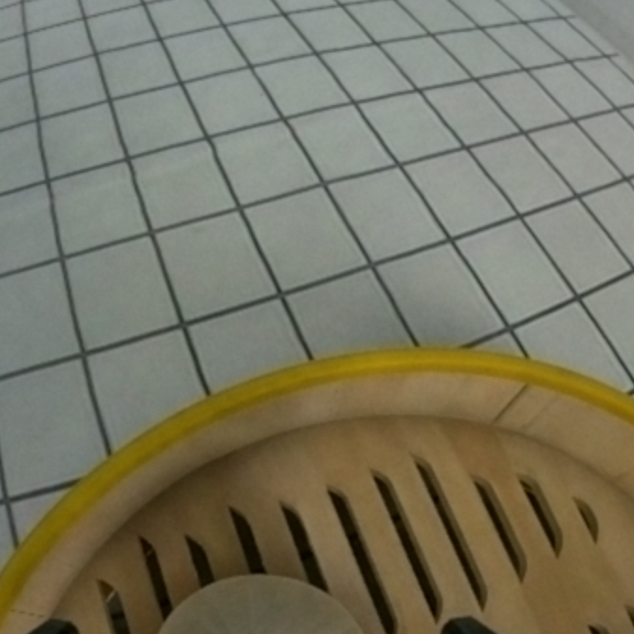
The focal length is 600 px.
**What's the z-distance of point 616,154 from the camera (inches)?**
That's 11.6 in.

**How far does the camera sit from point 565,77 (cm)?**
32.9 cm from the camera.

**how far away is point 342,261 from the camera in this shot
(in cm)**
The depth is 24.3 cm.

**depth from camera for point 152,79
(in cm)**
It's 29.6 cm away.

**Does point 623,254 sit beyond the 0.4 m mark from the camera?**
No

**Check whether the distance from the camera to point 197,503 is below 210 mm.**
Yes

